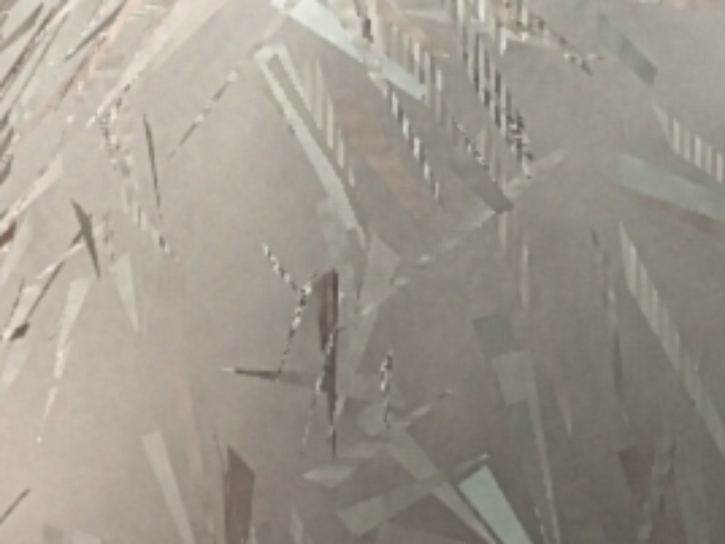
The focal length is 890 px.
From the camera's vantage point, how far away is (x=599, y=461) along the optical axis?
19 millimetres

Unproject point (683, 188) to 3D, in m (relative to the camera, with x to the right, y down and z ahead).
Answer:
(0.007, -0.002, 0.018)

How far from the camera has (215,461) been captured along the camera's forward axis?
0.02 metres

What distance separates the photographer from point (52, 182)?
1.06 inches

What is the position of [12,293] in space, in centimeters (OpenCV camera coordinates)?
(-1.2, 0.1, 2.9)

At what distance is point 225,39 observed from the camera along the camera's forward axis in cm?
2.3

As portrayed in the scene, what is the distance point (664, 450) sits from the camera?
0.71 inches

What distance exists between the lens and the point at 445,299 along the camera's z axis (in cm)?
2.0

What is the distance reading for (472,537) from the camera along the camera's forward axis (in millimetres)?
21

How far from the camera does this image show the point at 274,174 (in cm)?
2.2
